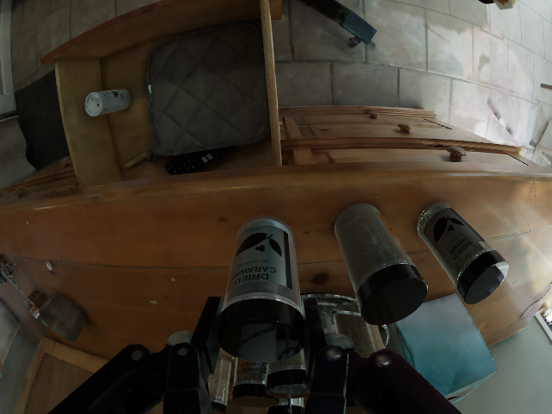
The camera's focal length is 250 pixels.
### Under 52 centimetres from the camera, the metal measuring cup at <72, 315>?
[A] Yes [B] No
A

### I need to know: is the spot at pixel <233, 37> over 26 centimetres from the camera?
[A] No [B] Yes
B

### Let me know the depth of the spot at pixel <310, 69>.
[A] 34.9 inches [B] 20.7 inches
A

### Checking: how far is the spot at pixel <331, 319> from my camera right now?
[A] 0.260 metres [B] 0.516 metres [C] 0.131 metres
A

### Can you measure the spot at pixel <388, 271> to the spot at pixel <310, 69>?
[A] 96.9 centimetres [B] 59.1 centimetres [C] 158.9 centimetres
A

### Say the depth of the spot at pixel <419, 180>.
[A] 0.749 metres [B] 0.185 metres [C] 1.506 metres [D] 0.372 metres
B

